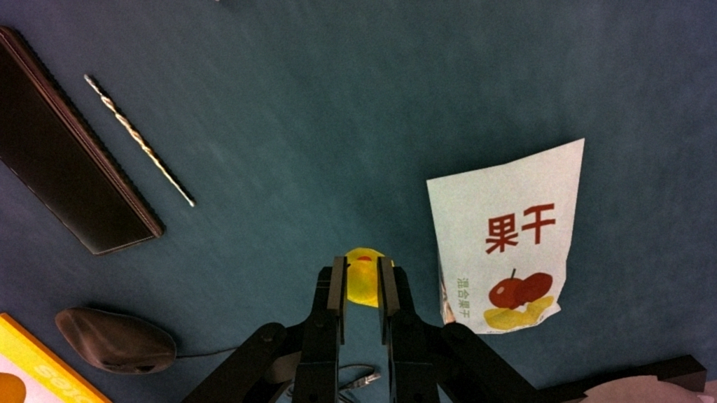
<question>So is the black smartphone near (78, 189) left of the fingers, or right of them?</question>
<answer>Left</answer>
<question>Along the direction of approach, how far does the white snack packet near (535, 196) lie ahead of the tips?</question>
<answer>7.3 cm</answer>
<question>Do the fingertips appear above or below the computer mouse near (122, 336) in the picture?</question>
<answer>Above</answer>
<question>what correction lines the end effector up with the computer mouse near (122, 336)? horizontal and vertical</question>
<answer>23.2 cm to the left, 14.2 cm down</answer>
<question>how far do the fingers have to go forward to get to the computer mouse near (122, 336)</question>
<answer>7.7 cm</answer>
